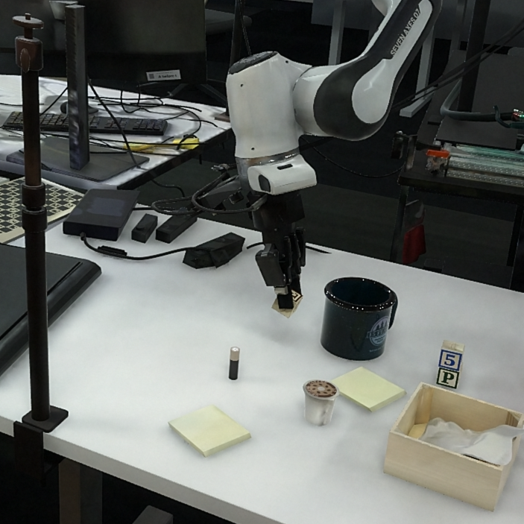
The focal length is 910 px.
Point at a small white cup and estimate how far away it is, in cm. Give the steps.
Position in the image: (326, 390)
Endpoints: (321, 379), (321, 425)
Size in the image = 425 - 379 = 46 px
Real size ≈ 6.1 cm
Depth = focal length * real size / size in the image = 910 * 6.1 / 46 = 120.7 cm
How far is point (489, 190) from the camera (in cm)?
166.0
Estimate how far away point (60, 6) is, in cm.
198.6
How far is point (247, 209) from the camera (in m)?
1.206
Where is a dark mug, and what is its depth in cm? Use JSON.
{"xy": [365, 308], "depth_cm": 130.9}
